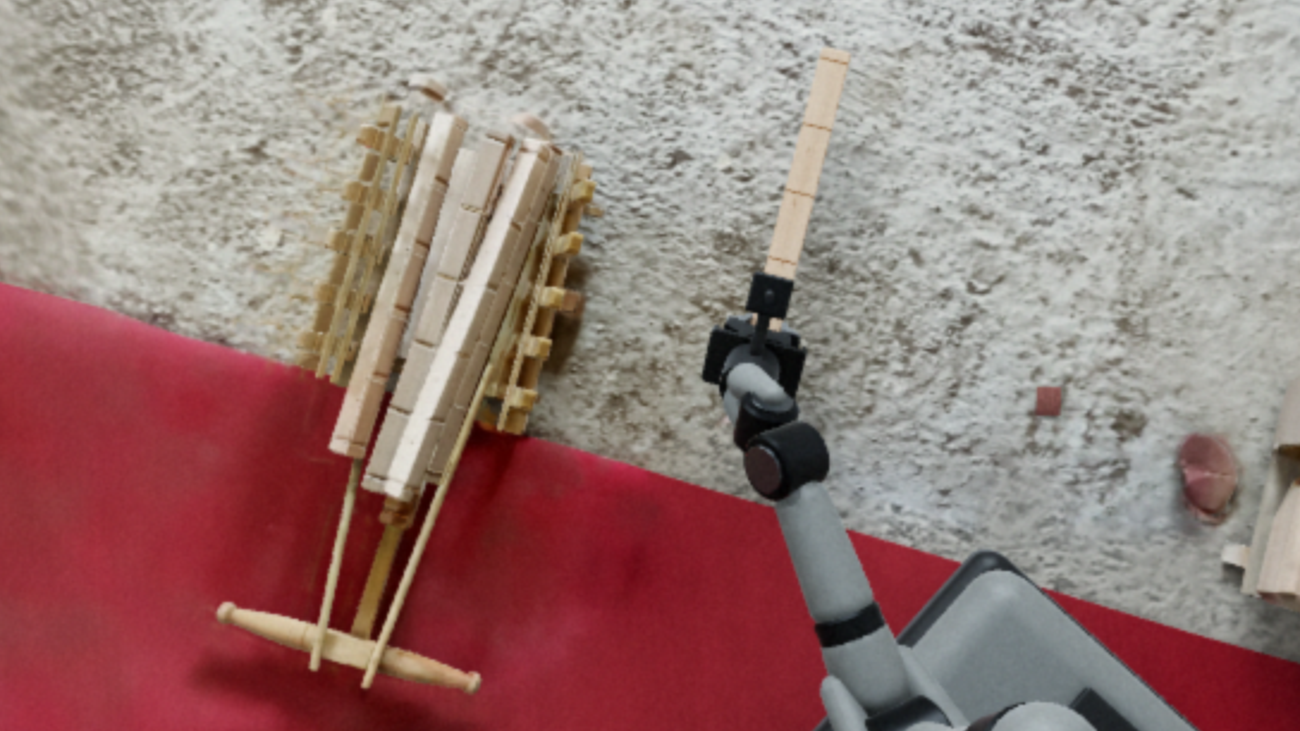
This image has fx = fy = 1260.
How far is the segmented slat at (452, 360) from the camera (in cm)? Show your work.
Actual size ≈ 42.6 cm
Edges: (397, 499), (541, 141)
Size in the image = sqrt((541 - 397)^2 + (499 - 141)^2) = 386 px
Distance = focal length * actual size / size in the image = 1260 * 42.6 / 386 = 139.1 cm
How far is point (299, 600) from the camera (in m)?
1.473
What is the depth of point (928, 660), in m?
1.248
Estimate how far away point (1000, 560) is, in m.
1.331
